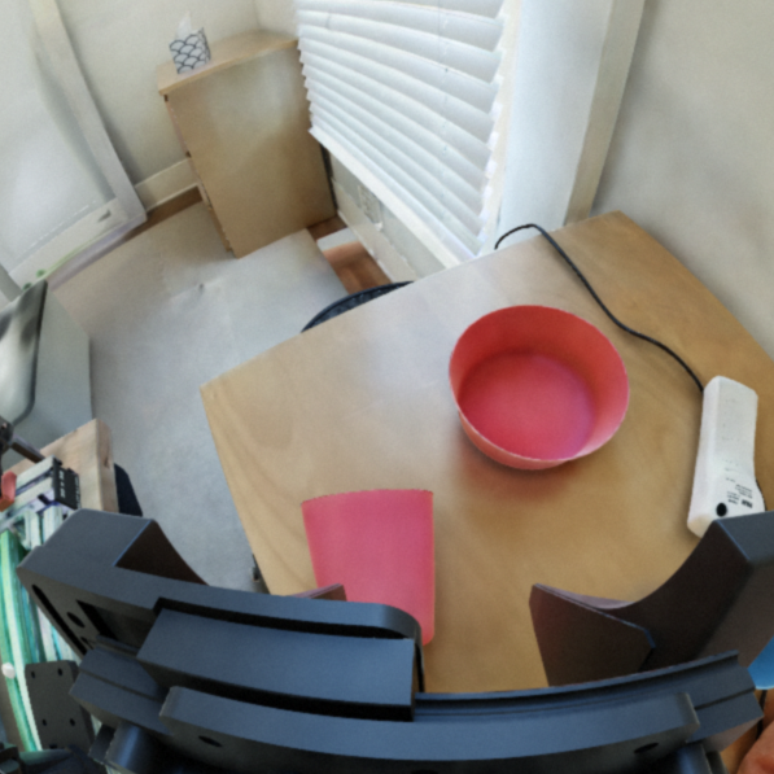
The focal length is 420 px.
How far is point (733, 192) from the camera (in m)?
0.30
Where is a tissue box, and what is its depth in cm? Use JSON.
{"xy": [189, 53], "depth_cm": 82.7}
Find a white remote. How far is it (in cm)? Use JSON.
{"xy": [709, 497], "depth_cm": 23.6}
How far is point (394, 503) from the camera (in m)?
0.20
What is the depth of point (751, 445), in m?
0.26
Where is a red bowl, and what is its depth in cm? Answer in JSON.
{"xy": [542, 396], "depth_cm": 30.7}
